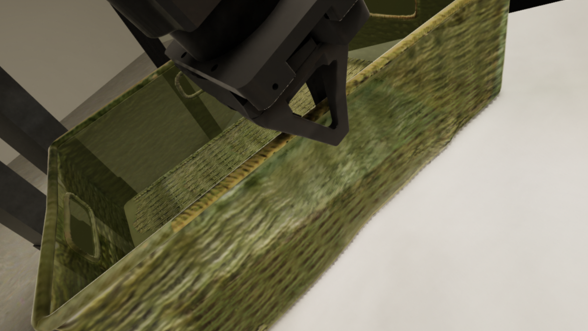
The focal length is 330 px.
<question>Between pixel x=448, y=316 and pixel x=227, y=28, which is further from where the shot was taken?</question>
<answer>Pixel x=448, y=316</answer>
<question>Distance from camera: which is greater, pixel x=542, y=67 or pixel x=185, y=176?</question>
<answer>Pixel x=185, y=176</answer>
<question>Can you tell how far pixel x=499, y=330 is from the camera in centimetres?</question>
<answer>18.4 cm</answer>
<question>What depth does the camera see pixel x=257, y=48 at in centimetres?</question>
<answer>12.1 cm</answer>
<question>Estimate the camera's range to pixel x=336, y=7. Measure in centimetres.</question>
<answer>12.0 cm</answer>
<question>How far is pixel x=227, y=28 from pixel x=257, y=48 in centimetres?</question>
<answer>1.7 cm</answer>
